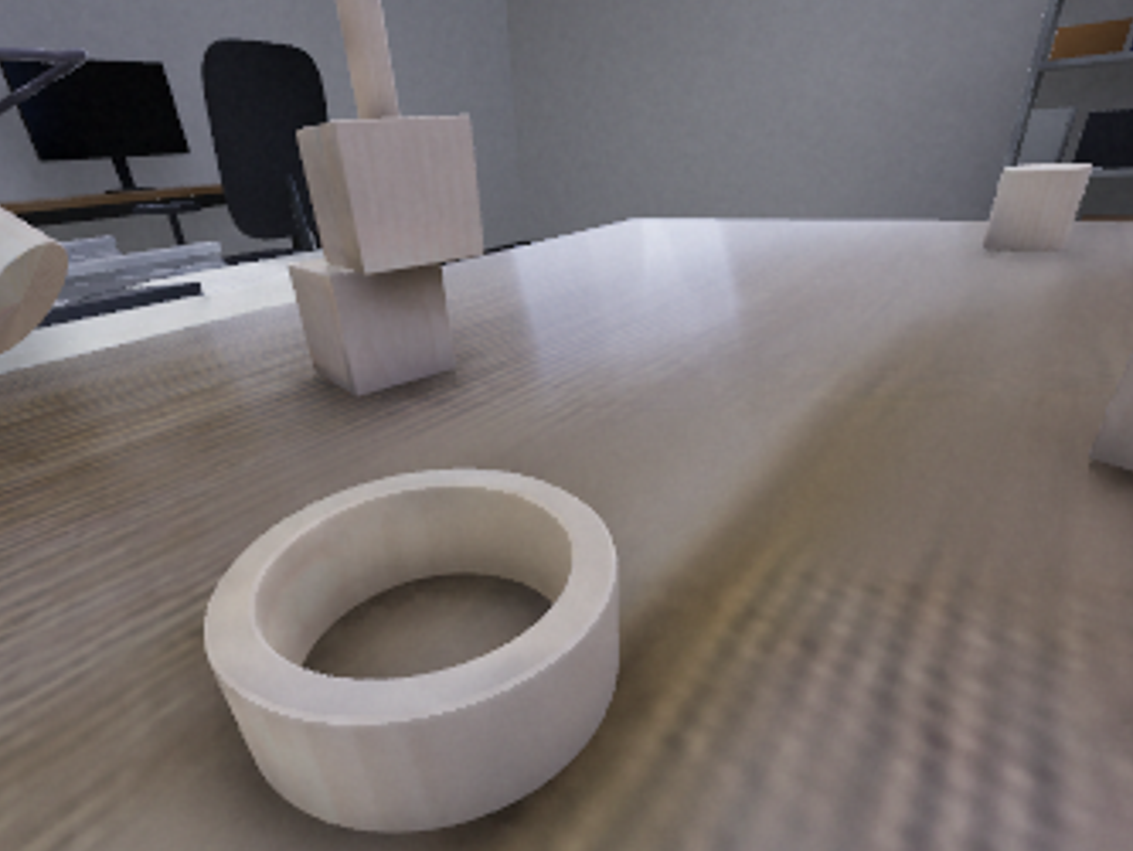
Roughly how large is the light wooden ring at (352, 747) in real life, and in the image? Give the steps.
Physical size: about 3.7 cm
Edges: (241, 732), (615, 559)
Apparent size = sqrt((615 - 241)^2 + (732 - 559)^2) = 412 px
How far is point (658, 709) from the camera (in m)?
0.063
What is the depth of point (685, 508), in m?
0.097
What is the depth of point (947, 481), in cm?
9.9
